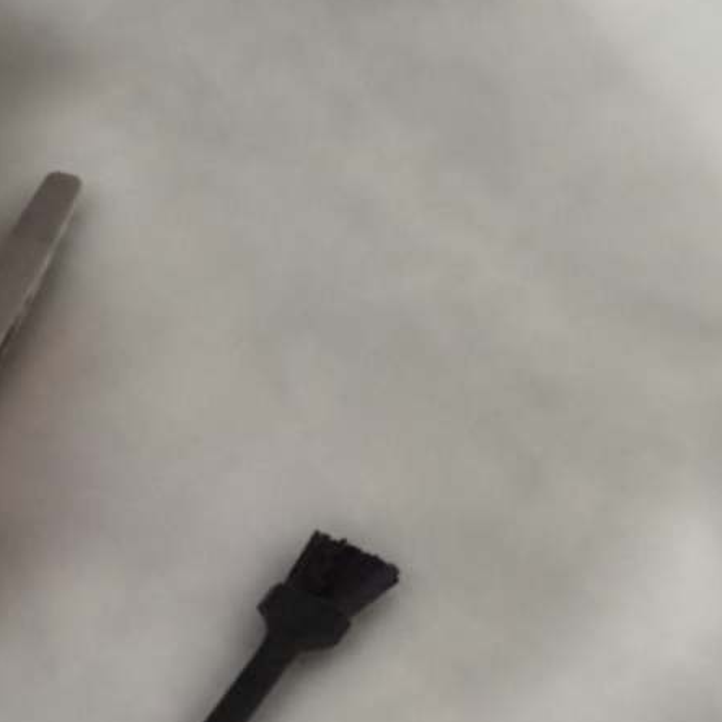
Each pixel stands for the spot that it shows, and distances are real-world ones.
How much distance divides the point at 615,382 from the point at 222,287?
71 mm

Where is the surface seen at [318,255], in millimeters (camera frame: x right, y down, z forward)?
(-7, -19, 578)

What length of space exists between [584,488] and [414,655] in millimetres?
46

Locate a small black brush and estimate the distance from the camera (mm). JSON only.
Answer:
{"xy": [361, 579], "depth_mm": 522}

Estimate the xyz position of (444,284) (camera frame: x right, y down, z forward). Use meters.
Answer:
(0.015, -0.013, 0.574)

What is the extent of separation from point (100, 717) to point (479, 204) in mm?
131

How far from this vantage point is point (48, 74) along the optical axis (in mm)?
607

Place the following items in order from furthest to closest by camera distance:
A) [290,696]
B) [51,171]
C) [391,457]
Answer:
[51,171] > [391,457] > [290,696]

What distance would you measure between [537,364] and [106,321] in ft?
0.245

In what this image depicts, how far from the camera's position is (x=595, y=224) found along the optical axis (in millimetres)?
586

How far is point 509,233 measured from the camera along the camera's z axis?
58.3 cm

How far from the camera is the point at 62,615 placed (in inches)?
20.53

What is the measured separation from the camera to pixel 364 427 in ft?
1.807

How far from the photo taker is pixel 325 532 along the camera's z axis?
1.755 ft

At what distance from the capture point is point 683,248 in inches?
22.92

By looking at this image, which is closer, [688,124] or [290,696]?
[290,696]

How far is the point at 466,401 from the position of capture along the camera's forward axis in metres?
0.555

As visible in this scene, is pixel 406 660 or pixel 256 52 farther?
pixel 256 52
